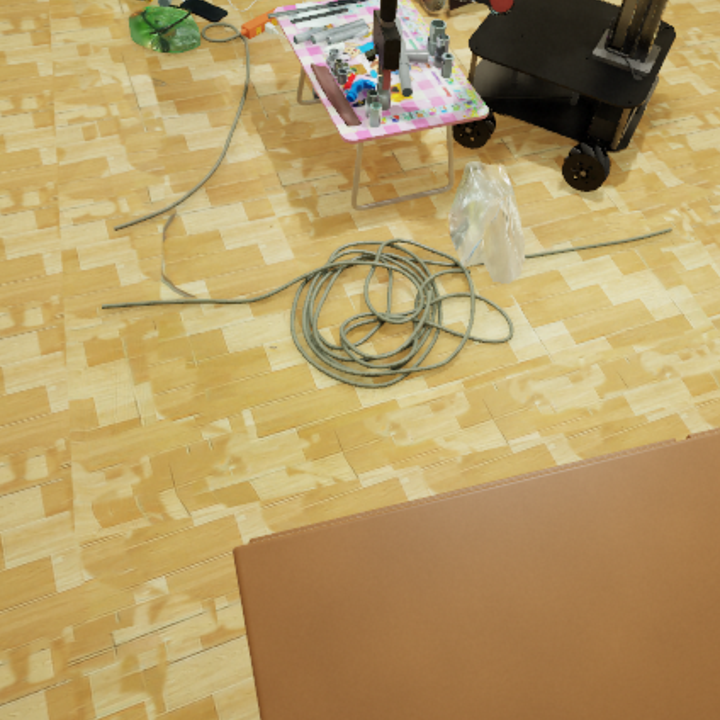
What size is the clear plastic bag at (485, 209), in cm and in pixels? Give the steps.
Actual size ≈ 30.6 cm
Opposite edges: (485, 165), (485, 267)
Size in pixels = 267 - 165 = 102 px
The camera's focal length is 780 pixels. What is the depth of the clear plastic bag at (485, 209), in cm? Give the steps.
Depth = focal length × actual size / size in pixels = 780 × 30.6 / 102 = 234.0 cm
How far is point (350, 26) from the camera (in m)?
2.376
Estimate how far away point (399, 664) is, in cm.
88.4
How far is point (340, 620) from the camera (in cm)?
90.6
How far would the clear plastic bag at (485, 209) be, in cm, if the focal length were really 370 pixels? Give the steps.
Depth = focal length × actual size / size in pixels = 370 × 30.6 / 102 = 111.0 cm
